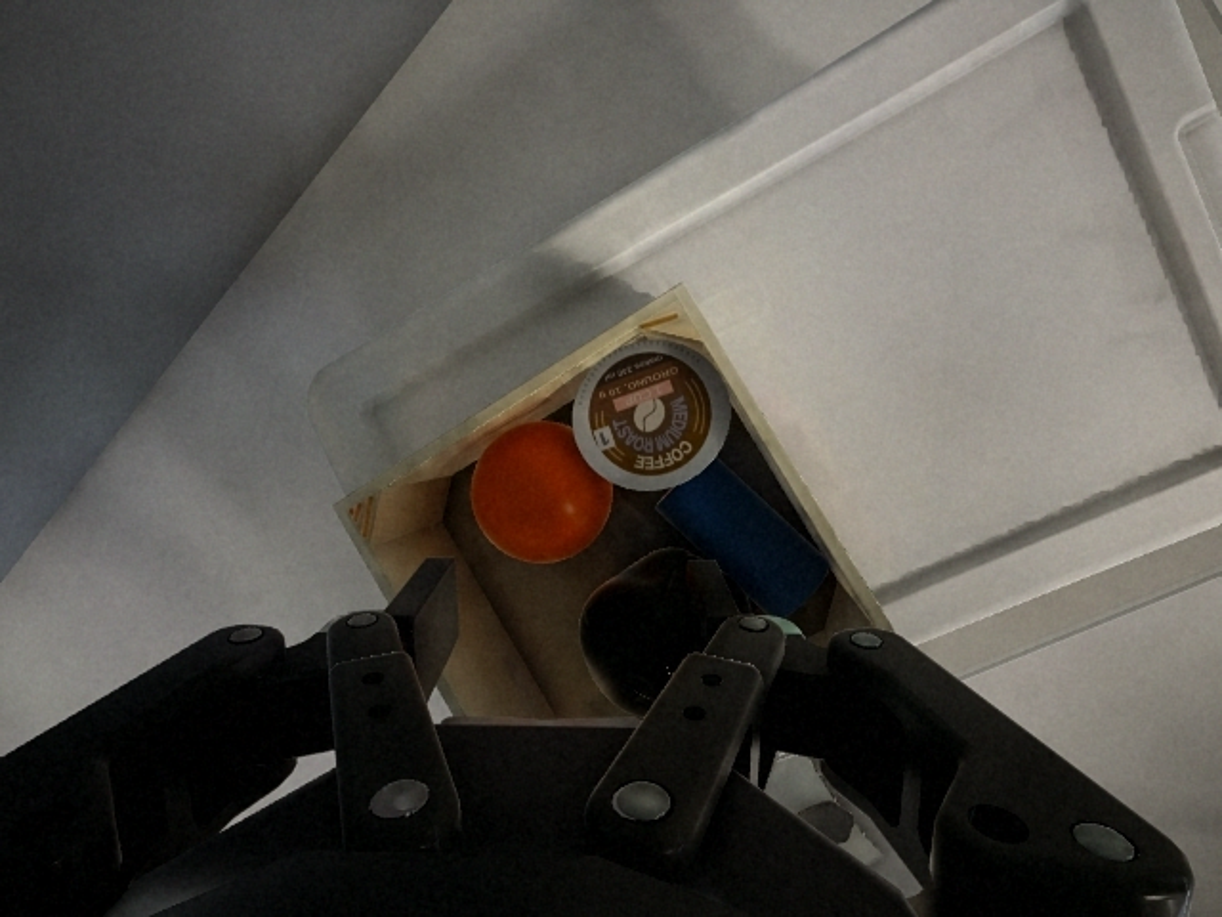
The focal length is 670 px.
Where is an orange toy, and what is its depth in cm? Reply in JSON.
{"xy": [556, 484], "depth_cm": 21.3}
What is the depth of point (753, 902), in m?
0.066
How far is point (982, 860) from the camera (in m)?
0.069
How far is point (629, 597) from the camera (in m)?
0.217
